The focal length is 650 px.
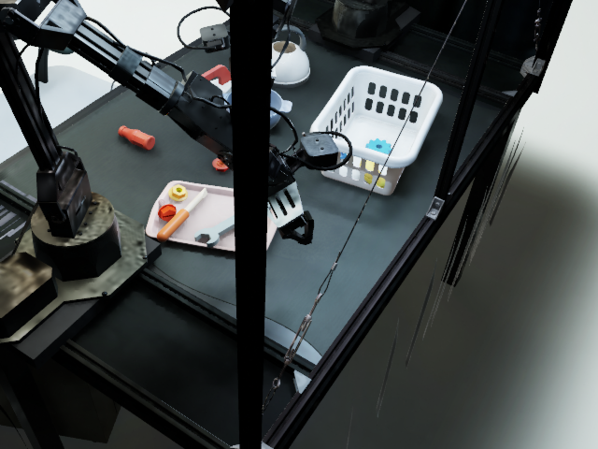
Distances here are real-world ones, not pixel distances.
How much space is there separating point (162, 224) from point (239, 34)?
79.4cm

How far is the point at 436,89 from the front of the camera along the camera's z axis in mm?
1315

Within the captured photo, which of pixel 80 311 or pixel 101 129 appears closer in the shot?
pixel 80 311

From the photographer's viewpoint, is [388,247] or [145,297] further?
[388,247]

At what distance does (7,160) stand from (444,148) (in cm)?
87.5

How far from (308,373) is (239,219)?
48.5 cm

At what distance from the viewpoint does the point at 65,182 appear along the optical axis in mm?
938

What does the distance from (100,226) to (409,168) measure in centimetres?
62.7

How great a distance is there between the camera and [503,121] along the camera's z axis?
141.6 cm

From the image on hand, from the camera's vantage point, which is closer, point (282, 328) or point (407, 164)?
point (282, 328)

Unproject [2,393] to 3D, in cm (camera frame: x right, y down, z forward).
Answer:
(-69.6, 39.6, 153.3)

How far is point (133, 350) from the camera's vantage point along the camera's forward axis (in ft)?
3.224

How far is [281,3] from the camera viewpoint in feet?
3.745

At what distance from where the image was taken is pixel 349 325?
1013 millimetres

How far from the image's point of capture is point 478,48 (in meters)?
0.973

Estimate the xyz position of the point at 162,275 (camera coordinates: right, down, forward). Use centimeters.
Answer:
(-22.8, 8.5, 108.7)

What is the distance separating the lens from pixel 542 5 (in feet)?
4.927
